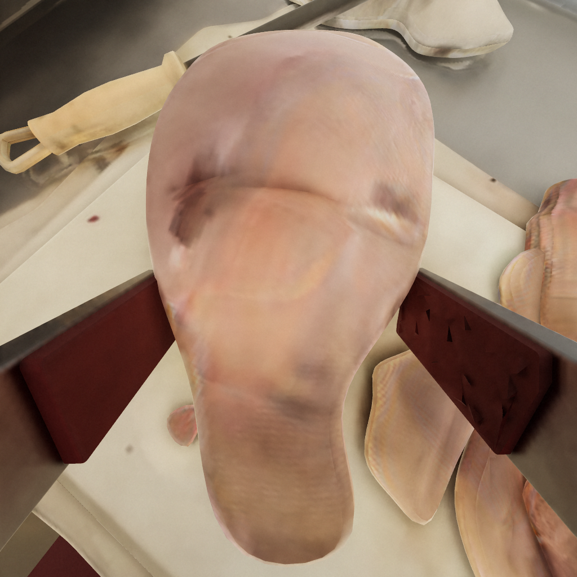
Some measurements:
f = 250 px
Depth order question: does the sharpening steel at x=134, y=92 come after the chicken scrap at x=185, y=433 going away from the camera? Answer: Yep
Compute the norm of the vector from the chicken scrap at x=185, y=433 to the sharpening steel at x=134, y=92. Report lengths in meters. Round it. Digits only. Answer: 0.21
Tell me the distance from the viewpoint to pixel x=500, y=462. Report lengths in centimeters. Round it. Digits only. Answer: 12
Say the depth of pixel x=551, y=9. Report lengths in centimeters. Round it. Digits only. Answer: 24
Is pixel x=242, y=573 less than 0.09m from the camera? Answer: Nope
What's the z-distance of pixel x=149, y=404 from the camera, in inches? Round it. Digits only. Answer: 5
